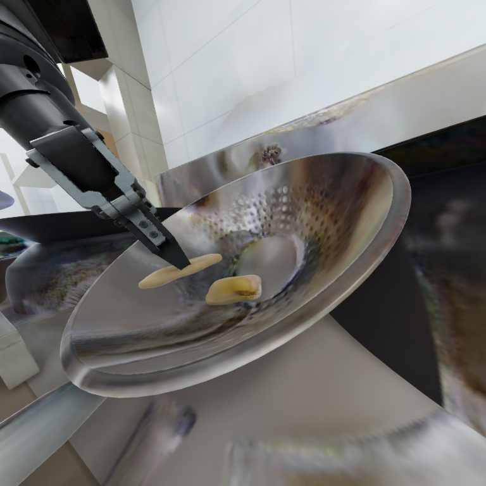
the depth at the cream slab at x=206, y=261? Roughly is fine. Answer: Its depth is about 14 centimetres.
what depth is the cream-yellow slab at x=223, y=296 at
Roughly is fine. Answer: About 18 centimetres.
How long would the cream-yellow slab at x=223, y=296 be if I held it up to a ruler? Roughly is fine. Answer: That's around 7 centimetres.
